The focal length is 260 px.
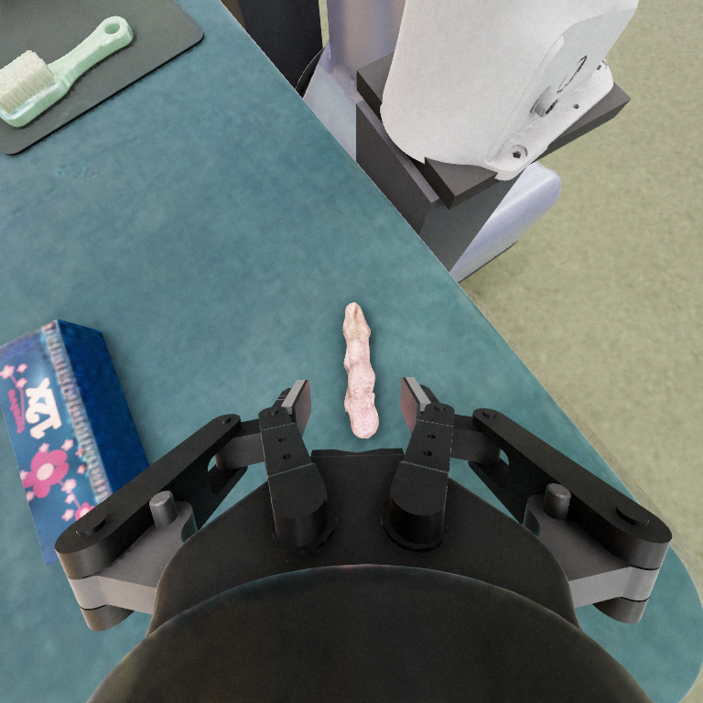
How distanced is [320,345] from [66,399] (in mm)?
182

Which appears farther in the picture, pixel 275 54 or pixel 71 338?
pixel 275 54

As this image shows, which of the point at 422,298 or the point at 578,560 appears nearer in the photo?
the point at 578,560

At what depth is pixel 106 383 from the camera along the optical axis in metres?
0.20

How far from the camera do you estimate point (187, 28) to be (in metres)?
0.29

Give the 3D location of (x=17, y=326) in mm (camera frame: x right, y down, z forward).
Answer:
(-296, -22, 227)

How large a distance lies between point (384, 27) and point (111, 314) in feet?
1.56

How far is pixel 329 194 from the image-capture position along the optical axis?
247mm

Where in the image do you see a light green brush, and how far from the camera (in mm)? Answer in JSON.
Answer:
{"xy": [18, 90], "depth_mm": 250}

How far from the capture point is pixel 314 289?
0.751 feet

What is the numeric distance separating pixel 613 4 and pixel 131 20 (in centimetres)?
46.3

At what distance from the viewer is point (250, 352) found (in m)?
0.22

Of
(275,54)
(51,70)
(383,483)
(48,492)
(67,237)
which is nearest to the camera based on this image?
(383,483)

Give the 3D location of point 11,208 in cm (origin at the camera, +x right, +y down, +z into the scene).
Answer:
(-33.2, -14.0, 25.0)

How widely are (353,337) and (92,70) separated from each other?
1.356 ft

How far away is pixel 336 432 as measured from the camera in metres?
0.21

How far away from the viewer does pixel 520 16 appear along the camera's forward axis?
152 millimetres

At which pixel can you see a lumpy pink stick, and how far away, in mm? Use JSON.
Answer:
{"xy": [356, 349], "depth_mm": 198}

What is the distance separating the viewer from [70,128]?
266mm
